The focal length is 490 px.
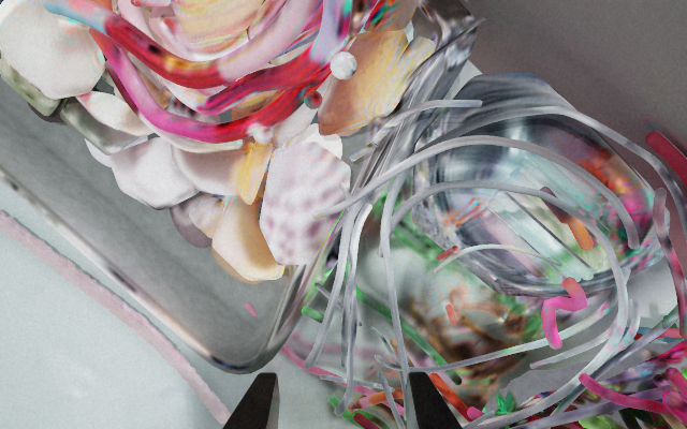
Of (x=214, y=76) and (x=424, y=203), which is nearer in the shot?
(x=214, y=76)

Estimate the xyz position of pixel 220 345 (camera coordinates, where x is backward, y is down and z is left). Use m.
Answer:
(-0.225, 0.061, 0.057)

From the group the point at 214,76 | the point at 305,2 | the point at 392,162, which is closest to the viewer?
the point at 305,2

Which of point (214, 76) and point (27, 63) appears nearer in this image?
point (214, 76)

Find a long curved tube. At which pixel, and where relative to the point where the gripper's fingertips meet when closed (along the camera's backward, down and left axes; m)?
(104, 26), offset (-0.083, -0.115, 0.095)

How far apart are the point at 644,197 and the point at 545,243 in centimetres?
4.4

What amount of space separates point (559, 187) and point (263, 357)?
150 mm

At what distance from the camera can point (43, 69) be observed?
8.25 inches

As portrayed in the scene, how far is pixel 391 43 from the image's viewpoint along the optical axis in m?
0.22

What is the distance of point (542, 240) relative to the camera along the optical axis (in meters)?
0.22

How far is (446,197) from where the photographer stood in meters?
0.23

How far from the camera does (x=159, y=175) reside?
226 mm

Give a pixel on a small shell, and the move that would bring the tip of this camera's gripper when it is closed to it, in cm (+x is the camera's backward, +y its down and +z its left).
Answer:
(150, 168), offset (-11.3, -6.1, 8.9)

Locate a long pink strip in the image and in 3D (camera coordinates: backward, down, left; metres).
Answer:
[108, 302], at (-0.249, 0.045, 0.120)

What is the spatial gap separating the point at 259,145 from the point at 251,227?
40mm

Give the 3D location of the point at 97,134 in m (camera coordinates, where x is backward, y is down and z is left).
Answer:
(-0.229, -0.038, 0.116)

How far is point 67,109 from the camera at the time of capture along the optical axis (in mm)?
229

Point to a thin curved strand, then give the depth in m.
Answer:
(655, 163), 0.177 m

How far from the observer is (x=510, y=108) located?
0.20 meters

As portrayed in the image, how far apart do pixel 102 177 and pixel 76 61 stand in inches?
2.34

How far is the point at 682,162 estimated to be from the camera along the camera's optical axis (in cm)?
15.7
